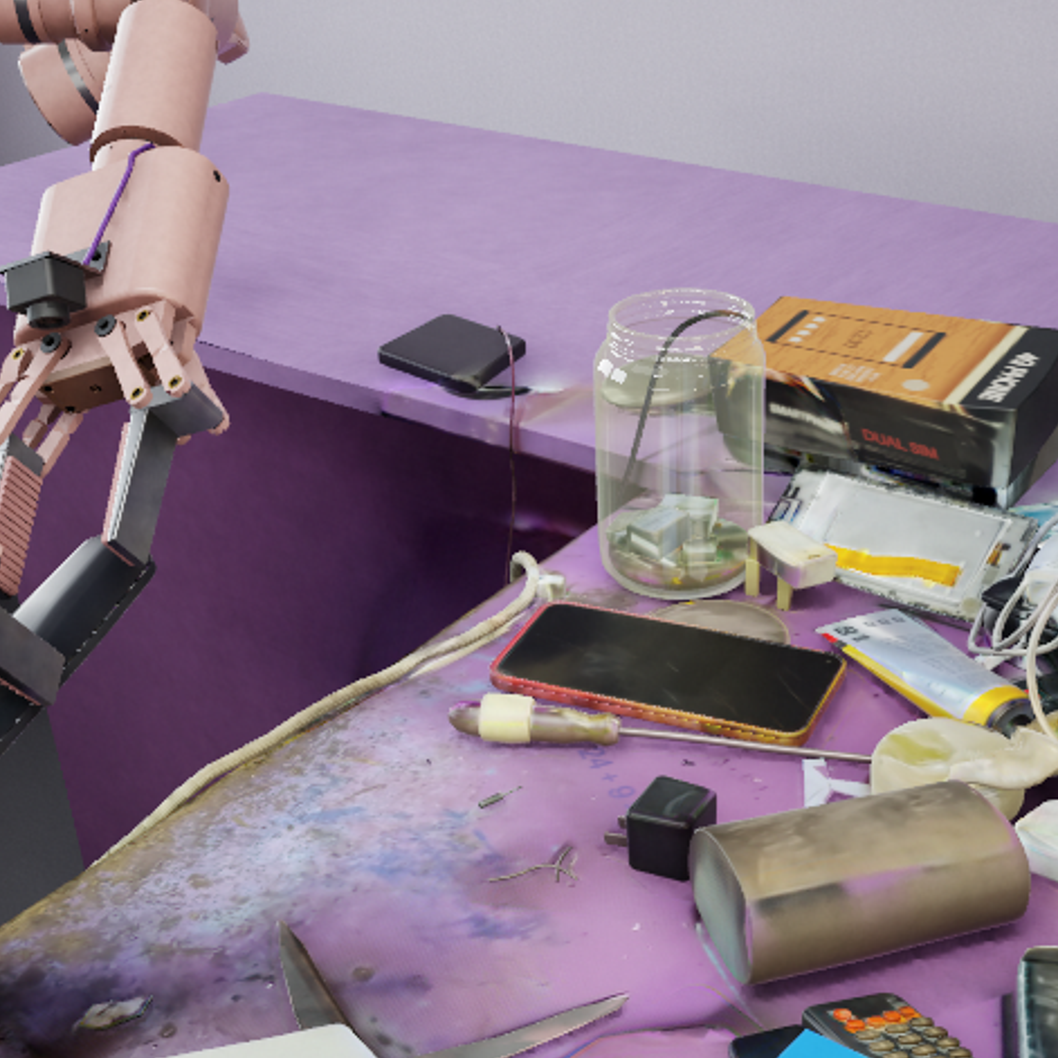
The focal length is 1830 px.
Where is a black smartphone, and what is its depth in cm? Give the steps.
Location: (578, 659)
Edge pixels: (510, 641), (828, 704)
Span in the image = √((828 − 510)² + (704 − 641)²) = 324 px
Actual span ≈ 16.7 cm
Distance = focal length × actual span ÷ span in the image = 1830 × 16.7 ÷ 324 = 94.3 cm
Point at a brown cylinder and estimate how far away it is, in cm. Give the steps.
Location: (949, 852)
Edge pixels: (701, 912), (1021, 840)
Span in the image = √((1021 − 701)² + (912 − 840)²) = 328 px
Actual span ≈ 12.9 cm
Distance = focal length × actual span ÷ span in the image = 1830 × 12.9 ÷ 328 = 72.0 cm
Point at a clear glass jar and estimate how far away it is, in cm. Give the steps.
Location: (701, 340)
Edge pixels: (679, 288), (679, 599)
Span in the image = 599 − 288 = 311 px
Actual span ≈ 16.7 cm
Distance = focal length × actual span ÷ span in the image = 1830 × 16.7 ÷ 311 = 98.3 cm
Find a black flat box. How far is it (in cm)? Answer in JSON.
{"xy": [466, 344], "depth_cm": 123.4}
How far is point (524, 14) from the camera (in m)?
2.409
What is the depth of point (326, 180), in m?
1.655
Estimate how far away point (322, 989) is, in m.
0.708
